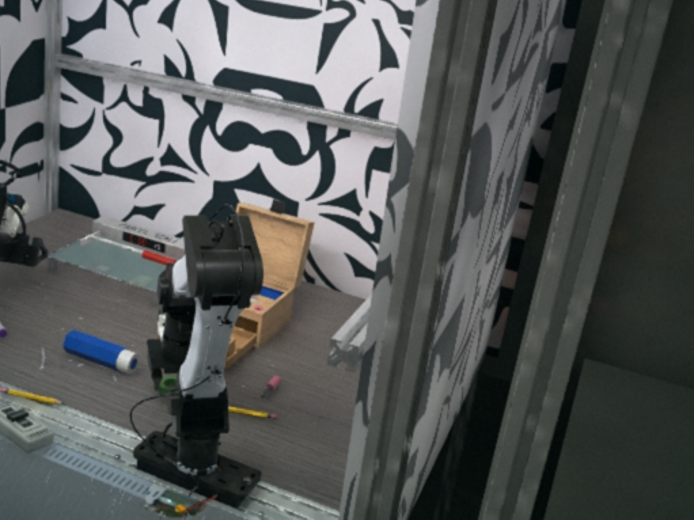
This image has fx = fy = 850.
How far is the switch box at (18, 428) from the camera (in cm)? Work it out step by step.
Physical span: about 5.3 cm
Endpoints: (10, 440), (29, 414)
Span in pixels = sqrt((29 - 10)^2 + (440 - 414)^2) = 32 px
Distance = focal length * physical span / span in pixels = 850 * 5.3 / 32 = 140.8 cm
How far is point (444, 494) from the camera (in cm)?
206.4
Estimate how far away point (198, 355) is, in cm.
120.9
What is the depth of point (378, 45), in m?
1.821
